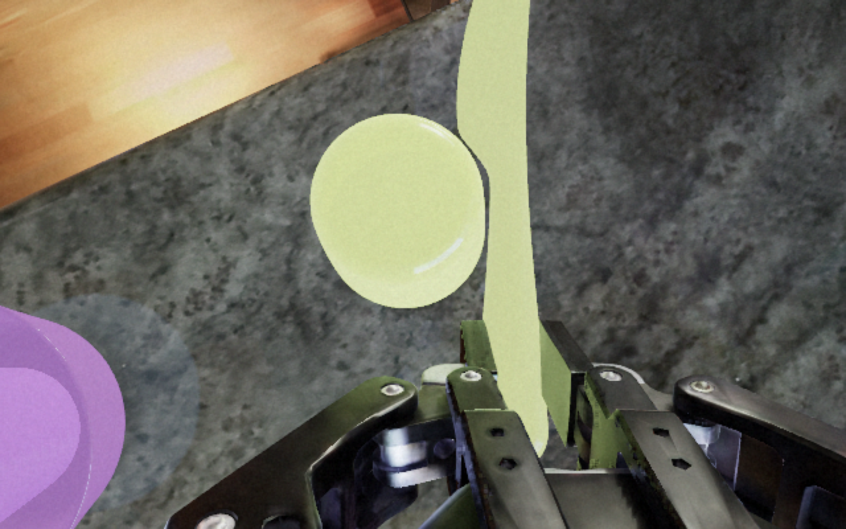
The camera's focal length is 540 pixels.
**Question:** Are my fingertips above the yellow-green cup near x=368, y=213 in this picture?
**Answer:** no

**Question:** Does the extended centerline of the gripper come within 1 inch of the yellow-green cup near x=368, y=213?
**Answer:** no

